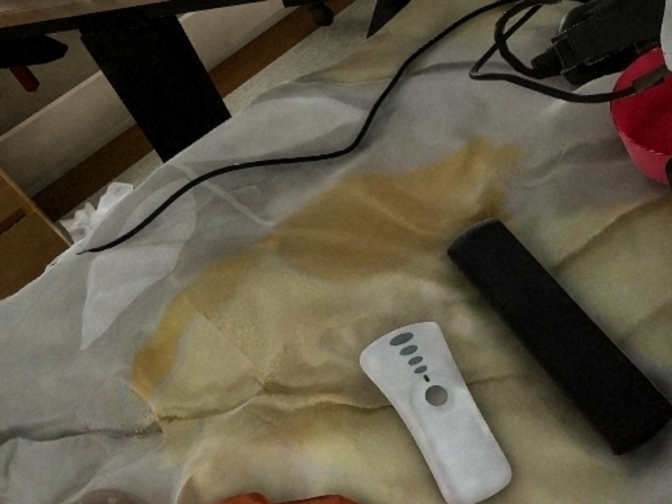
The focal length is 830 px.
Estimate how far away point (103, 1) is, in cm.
88.9
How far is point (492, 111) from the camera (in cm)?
73.4
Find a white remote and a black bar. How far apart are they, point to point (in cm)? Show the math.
White remote: pixel (442, 400), depth ~ 54.8 cm
Black bar: pixel (534, 314), depth ~ 59.4 cm
Offset across the image ~ 8.9 cm
Depth offset = 59.4 - 54.8 = 4.6 cm
Distance = sqrt(offset across the image**2 + depth offset**2) = sqrt(8.9**2 + 4.6**2) = 10.0 cm
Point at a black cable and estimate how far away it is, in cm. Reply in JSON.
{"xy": [500, 3], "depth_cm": 81.3}
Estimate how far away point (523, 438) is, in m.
0.553
